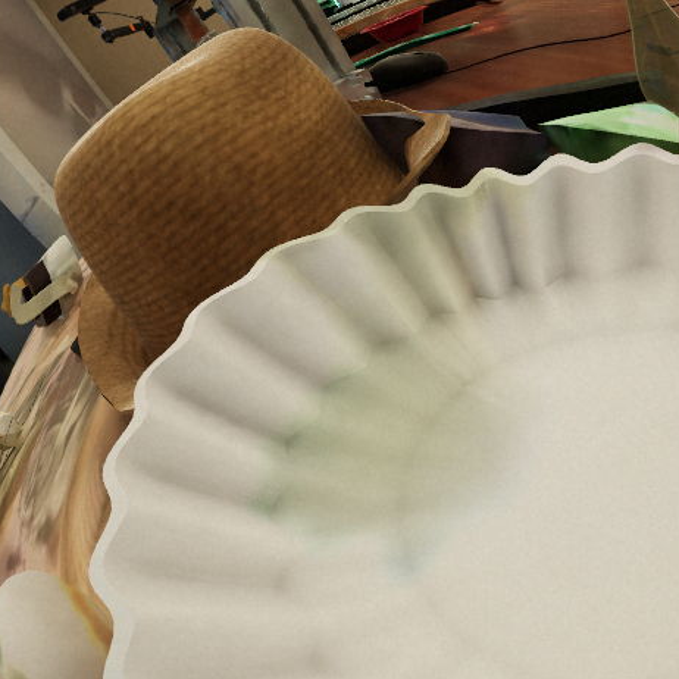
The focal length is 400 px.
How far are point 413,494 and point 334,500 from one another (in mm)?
15

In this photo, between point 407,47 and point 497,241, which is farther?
point 407,47

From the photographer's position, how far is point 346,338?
8.0 cm

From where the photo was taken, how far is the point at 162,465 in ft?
0.201

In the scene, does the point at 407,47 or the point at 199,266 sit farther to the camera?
the point at 407,47

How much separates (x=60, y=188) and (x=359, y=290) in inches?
6.29

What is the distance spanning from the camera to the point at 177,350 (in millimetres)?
66

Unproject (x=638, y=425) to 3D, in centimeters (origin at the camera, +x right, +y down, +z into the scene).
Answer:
(5.1, 1.5, 5.4)

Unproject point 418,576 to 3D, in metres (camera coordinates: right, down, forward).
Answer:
(0.012, 0.040, 0.059)

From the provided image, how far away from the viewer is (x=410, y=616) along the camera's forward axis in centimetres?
5.3

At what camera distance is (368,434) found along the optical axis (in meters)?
0.076

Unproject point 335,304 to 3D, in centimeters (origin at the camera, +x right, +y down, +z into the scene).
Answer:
(-0.1, -0.7, 8.2)

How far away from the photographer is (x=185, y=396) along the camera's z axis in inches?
2.73

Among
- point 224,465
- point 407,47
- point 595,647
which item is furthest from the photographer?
point 407,47

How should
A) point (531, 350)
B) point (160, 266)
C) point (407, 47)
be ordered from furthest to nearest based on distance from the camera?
point (407, 47)
point (160, 266)
point (531, 350)

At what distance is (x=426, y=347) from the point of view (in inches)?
3.37

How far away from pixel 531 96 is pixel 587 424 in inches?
8.08

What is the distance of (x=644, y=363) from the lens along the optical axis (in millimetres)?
62

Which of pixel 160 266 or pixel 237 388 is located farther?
pixel 160 266

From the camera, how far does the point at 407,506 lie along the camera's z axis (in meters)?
0.068

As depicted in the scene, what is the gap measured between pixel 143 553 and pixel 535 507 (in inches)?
2.43

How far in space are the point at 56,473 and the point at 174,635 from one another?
282mm

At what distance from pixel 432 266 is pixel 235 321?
0.044 meters
